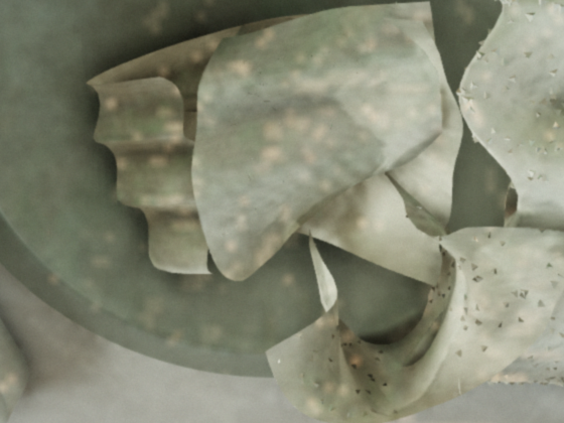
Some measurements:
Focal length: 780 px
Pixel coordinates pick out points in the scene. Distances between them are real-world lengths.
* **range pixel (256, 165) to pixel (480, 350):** 7.1 cm
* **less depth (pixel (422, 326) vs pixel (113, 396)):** pixel (422, 326)
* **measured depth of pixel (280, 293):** 25.2 cm
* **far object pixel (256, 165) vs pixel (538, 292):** pixel (256, 165)
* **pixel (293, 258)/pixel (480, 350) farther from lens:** pixel (293, 258)
